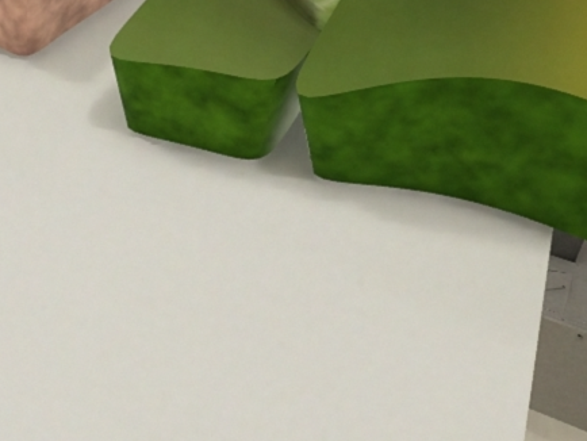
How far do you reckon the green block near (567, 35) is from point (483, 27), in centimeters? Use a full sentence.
The real-world distance between the green block near (567, 35) and point (483, 27) is approximately 2.3 cm.
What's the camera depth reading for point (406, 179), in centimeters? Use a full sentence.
Point (406, 179) has a depth from the camera of 28.5 cm.
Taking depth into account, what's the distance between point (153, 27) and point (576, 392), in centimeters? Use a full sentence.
A straight line from point (153, 27) to point (576, 392) would be 111.7 cm long.
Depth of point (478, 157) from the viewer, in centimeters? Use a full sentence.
The camera is separated from point (478, 157) by 27.4 cm.
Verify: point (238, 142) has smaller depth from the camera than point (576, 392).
yes
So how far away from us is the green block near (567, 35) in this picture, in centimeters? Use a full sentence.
In this image, the depth of the green block near (567, 35) is roughly 25.6 cm.
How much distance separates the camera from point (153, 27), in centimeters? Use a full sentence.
From the lens, point (153, 27) is about 28.2 cm away.
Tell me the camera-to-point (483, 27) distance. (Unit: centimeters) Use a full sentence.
Point (483, 27) is at a depth of 26.0 cm.
